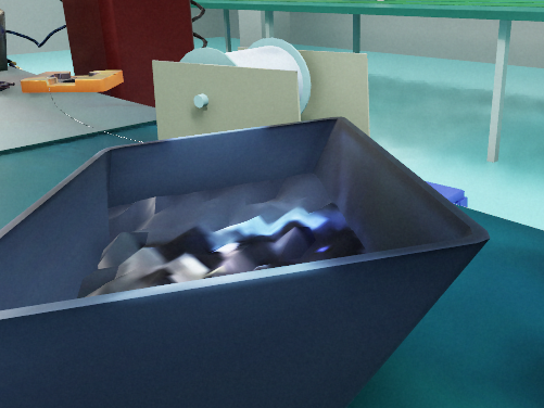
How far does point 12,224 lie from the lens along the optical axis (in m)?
0.147

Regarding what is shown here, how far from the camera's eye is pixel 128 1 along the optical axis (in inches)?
30.35

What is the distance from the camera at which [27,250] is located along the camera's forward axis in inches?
5.76

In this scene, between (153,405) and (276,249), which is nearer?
(153,405)

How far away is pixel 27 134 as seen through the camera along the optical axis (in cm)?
49.3

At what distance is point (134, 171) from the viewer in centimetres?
21.8

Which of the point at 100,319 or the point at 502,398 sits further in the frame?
the point at 502,398

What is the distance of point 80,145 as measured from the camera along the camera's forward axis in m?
0.465

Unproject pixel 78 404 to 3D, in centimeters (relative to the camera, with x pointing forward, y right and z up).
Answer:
(11.9, -3.8, -4.0)

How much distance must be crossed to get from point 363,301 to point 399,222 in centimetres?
4.3

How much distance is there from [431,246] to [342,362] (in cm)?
3.5

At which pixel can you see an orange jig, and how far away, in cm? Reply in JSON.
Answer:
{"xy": [41, 79], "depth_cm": 67.8}

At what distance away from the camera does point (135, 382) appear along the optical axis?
11.9 centimetres

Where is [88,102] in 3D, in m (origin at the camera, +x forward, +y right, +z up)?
(0.615, -0.190, 0.106)

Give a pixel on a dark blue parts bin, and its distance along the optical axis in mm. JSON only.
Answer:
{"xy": [243, 322], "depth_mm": 117}

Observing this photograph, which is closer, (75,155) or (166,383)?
(166,383)

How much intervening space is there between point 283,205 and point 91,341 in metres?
0.110

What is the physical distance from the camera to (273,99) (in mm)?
287
